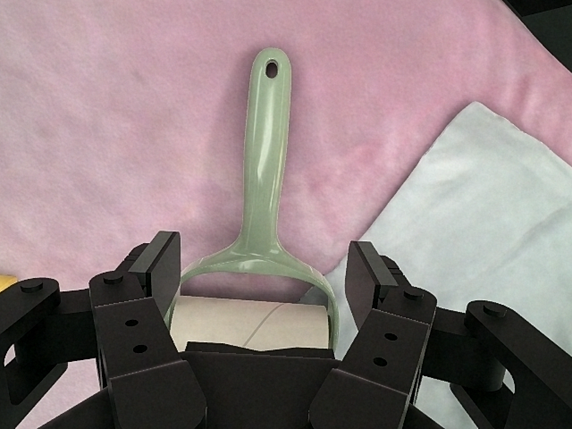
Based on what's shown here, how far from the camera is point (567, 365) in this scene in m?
0.088

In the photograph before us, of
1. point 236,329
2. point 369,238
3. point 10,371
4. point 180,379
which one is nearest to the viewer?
point 180,379

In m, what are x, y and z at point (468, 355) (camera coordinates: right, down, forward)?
(0.045, 0.034, 0.105)

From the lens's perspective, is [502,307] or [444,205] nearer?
[502,307]

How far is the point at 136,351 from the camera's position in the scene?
0.245 ft

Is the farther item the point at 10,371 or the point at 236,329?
the point at 236,329

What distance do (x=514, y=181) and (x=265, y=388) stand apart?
0.824 feet

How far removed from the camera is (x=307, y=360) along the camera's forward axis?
0.084 metres

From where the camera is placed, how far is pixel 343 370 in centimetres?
7.2

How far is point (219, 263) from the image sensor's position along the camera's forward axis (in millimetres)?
248

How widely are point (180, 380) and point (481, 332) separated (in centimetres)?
7.2

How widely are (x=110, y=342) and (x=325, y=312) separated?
0.213 m

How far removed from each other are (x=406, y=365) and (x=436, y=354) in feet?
0.123

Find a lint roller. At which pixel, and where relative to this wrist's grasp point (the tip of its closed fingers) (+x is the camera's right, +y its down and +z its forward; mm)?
(264, 202), offset (-4, -24, 82)

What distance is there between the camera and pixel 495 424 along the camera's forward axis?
0.319 ft

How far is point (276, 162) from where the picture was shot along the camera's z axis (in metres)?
0.234

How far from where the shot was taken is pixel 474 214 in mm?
280

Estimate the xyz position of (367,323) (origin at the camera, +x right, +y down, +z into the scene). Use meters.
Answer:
(0.017, 0.022, 0.088)
